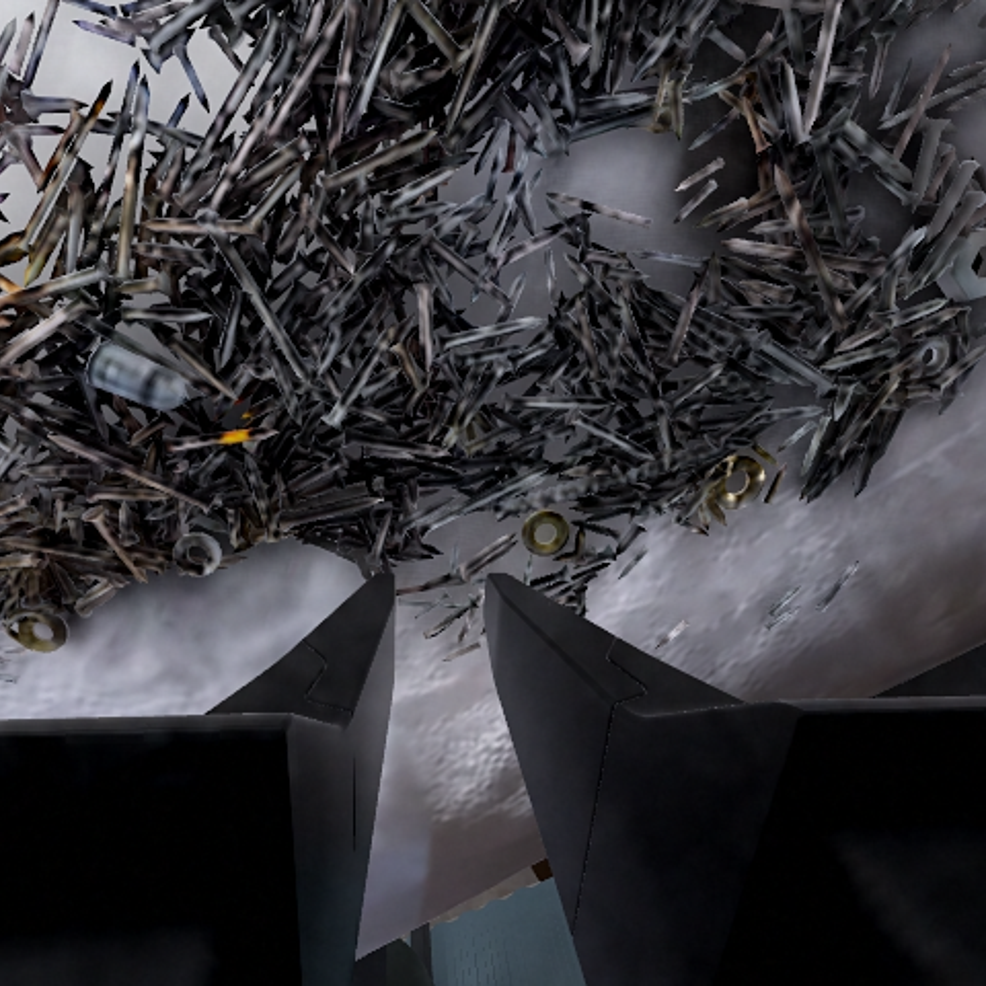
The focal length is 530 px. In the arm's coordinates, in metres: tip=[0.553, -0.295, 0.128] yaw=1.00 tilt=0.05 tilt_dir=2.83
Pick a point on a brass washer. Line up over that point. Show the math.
Brass washer: pixel (563, 535)
Where the gripper would land: (429, 537)
Offset right in the picture ≈ 0.036 m
Offset up in the picture ≈ 0.002 m
Picture right, in the arm's axes = (cos(yaw), sin(yaw)) = (cos(1.00), sin(1.00)) = (0.540, 0.841)
Picture up, in the arm's axes = (-sin(yaw), cos(yaw)) = (-0.841, 0.540)
Move = offset right × picture right + offset up × picture up = 0.036 × (0.540, 0.841) + 0.002 × (-0.841, 0.540) = (0.018, 0.031) m
Goal = tip + move = (0.553, -0.295) + (0.018, 0.031) = (0.571, -0.264) m
Distance to move = √(0.018² + 0.031²) = 0.036 m
Lined up before the move (within 0.02 m)? 0.036 ≥ 0.02, so no
